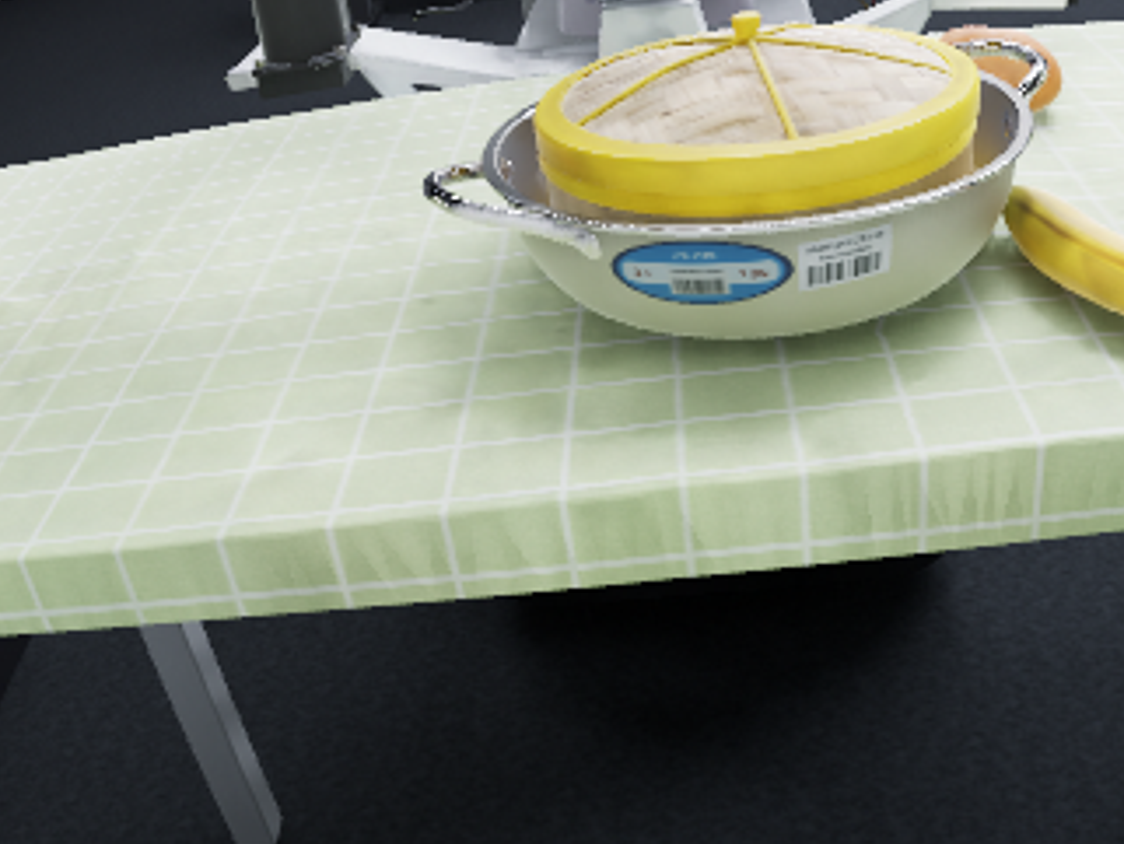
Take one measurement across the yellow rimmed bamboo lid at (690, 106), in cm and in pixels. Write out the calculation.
Actual size ≈ 21.4 cm
Endpoints: (533, 120), (979, 83)
Apparent size = √((979 - 533)² + (120 - 83)²) = 448 px
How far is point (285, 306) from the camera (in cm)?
71.9
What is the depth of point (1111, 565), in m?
1.60
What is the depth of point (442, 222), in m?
0.79
